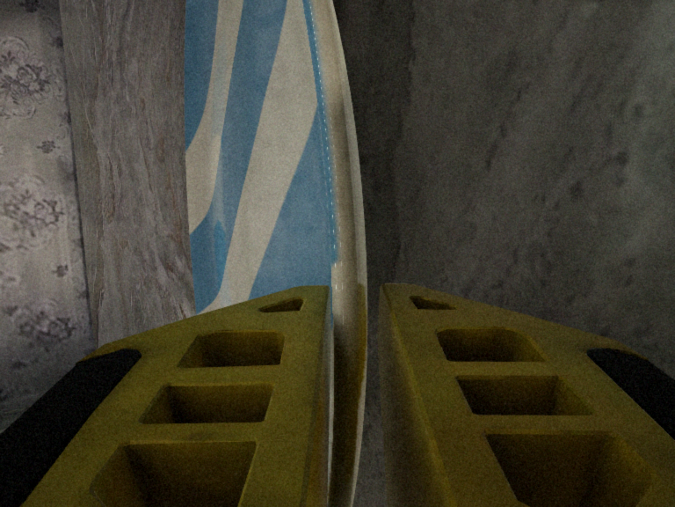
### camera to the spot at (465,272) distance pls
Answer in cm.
The depth is 13.4 cm.

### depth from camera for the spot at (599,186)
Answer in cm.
It's about 10.4 cm away.

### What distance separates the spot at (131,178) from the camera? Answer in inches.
About 13.8 in from the camera.

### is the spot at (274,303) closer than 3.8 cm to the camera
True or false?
False.

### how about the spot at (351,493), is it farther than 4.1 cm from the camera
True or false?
True.

